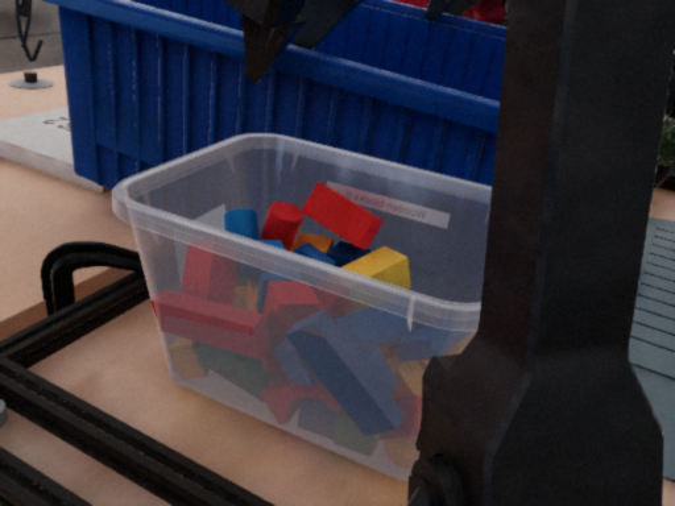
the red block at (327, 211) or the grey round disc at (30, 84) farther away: The grey round disc.
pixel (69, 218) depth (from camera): 69.7 centimeters.
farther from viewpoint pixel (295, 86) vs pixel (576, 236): Pixel (295, 86).
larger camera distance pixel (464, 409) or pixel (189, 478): Pixel (189, 478).
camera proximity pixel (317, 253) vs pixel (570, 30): Pixel (570, 30).
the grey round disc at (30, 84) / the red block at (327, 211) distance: 92.5 centimeters.
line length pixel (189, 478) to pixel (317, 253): 18.3 centimeters.
